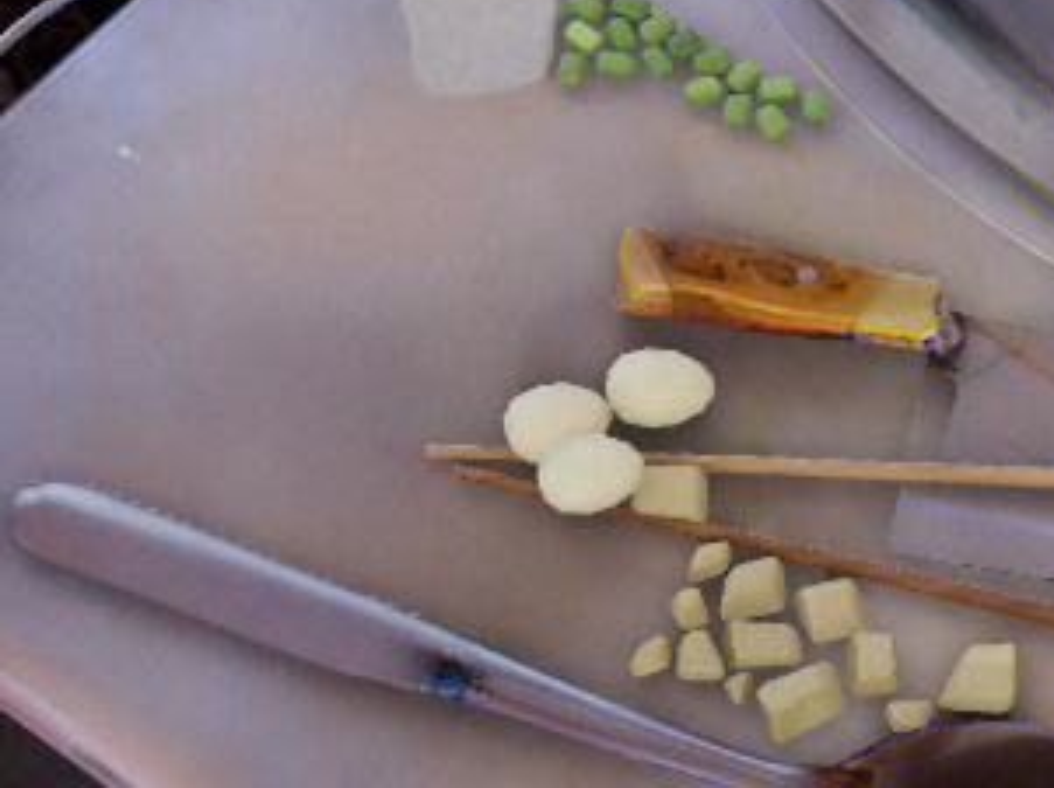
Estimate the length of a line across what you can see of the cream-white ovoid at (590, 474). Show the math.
Real size ~ 3.1 cm
Edges: (539, 474), (643, 474)
Size in the image = 643 - 539 = 104 px
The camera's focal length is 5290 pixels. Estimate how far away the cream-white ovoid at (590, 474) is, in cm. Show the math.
Depth = focal length * real size / size in the image = 5290 * 3.1 / 104 = 157.7 cm
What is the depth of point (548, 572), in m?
1.55
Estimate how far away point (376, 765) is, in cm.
150.3
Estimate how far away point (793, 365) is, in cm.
160.3
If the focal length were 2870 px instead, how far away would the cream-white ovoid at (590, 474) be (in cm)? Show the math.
Depth = focal length * real size / size in the image = 2870 * 3.1 / 104 = 85.5 cm
